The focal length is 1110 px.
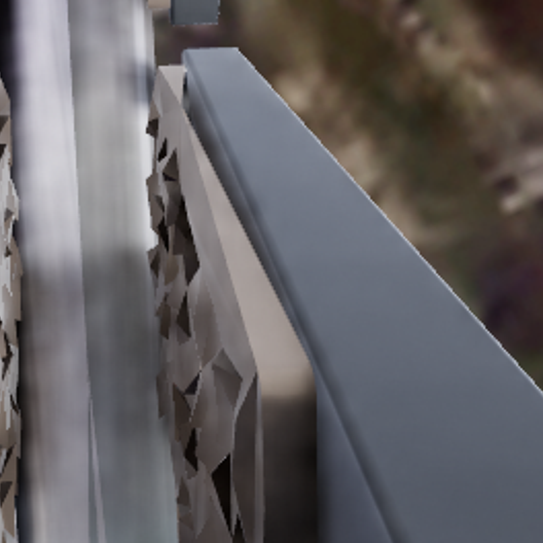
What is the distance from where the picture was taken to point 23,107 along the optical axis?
9.1 cm

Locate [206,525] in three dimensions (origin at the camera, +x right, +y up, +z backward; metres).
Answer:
(-0.003, -0.012, -0.056)

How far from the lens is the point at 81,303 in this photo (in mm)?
83

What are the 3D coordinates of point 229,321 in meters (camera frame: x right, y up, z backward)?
(-0.002, -0.002, -0.046)

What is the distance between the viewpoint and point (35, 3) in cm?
9.6

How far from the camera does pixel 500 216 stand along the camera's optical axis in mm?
191

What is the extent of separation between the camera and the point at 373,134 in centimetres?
19.8

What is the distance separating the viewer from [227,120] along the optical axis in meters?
0.065

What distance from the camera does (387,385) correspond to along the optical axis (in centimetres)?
3.9

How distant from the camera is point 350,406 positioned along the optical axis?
37mm

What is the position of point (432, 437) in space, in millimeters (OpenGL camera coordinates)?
(5, -5, -36)

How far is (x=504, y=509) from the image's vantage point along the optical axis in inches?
1.30
